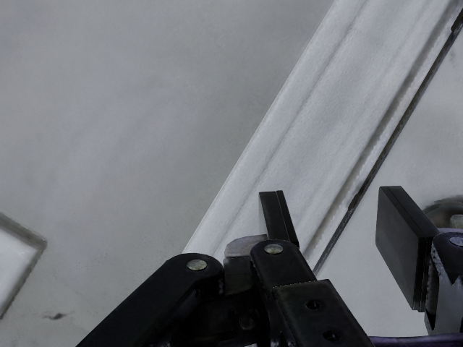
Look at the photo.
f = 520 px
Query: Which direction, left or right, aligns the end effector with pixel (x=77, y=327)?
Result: Left
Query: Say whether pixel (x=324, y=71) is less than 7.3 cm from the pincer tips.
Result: No
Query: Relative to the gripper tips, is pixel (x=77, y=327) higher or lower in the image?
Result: Lower
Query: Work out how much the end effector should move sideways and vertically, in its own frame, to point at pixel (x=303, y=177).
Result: 1.0 cm right and 2.6 cm down
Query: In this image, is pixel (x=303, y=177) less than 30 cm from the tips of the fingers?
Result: Yes
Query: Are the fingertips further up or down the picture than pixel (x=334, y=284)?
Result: Up
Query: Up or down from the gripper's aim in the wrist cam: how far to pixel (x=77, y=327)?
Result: 10.1 cm down
